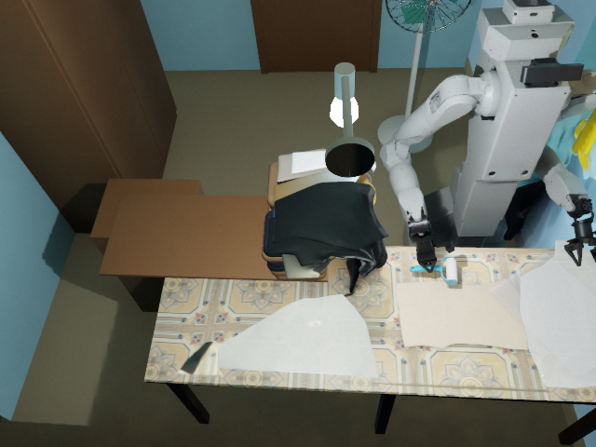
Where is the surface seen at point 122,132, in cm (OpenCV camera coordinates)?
(-95.3, -49.3, 269.5)

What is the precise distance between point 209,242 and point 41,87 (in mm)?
1030

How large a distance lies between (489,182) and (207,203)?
3.956ft

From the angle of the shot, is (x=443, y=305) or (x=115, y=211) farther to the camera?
(x=115, y=211)

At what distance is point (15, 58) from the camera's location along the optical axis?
208.3 cm

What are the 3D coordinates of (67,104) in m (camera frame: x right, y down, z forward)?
(-1.056, -0.544, 2.274)

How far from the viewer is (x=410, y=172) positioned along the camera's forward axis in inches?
75.96

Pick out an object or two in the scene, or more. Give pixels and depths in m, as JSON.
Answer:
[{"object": "white garment", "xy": [313, 157], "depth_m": 1.893}, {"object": "blue lint roller", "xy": [449, 263], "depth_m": 1.896}, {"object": "black garment", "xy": [352, 224], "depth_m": 1.686}, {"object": "translucent plastic bag", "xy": [326, 349], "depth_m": 1.763}, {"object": "clear plastic bag", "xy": [548, 289], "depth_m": 1.867}]

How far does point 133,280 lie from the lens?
2494 mm

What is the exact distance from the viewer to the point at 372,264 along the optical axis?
1645 mm

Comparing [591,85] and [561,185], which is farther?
[561,185]

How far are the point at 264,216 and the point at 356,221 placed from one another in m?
0.590

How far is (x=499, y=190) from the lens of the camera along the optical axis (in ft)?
6.635

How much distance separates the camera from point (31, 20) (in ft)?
6.345

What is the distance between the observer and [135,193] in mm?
2328

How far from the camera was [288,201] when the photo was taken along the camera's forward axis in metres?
1.796

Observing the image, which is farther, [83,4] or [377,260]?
[83,4]

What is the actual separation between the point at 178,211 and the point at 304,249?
2.637ft
